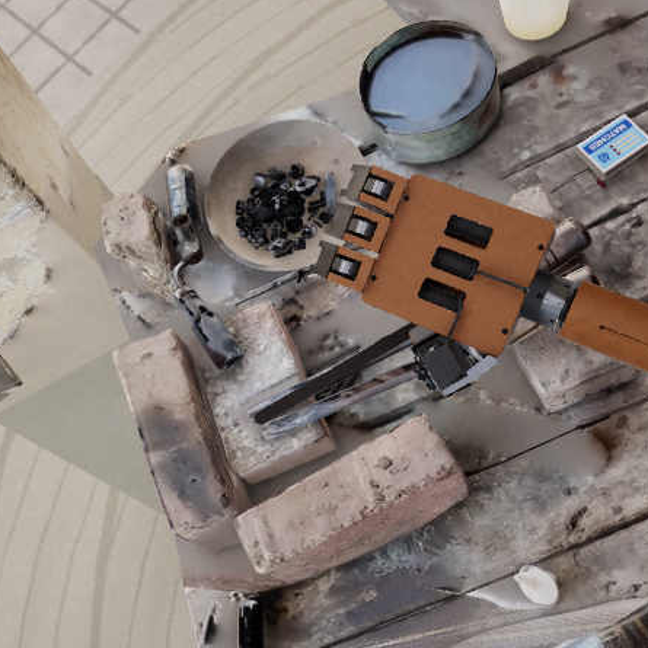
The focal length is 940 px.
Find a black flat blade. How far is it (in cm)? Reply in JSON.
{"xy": [321, 385], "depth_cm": 98.4}
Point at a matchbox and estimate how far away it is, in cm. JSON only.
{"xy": [602, 149], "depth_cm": 107.3}
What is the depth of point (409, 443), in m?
0.91
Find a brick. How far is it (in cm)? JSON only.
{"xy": [280, 533], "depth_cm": 91.1}
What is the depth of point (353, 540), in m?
0.93
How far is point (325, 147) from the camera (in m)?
1.18
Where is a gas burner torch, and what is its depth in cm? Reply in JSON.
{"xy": [208, 326], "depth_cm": 104.5}
